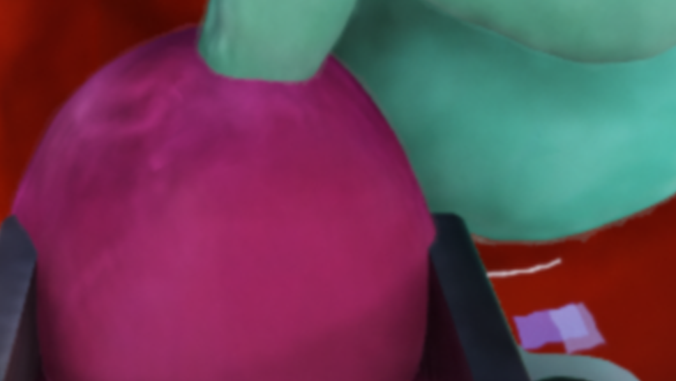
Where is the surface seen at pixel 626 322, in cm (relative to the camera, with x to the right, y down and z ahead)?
(5.2, 2.4, 19.4)

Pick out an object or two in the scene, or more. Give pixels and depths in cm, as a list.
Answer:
- pink radish plushie [282,220]: 11.3 cm

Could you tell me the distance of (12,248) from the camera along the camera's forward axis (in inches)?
4.73

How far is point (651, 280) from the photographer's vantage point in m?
0.195

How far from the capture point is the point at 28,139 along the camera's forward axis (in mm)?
152

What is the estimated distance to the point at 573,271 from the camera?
0.660ft

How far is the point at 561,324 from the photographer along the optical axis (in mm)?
197

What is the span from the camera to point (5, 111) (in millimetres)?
145

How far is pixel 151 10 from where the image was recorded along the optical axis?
0.573 feet

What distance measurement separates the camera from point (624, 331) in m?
0.194
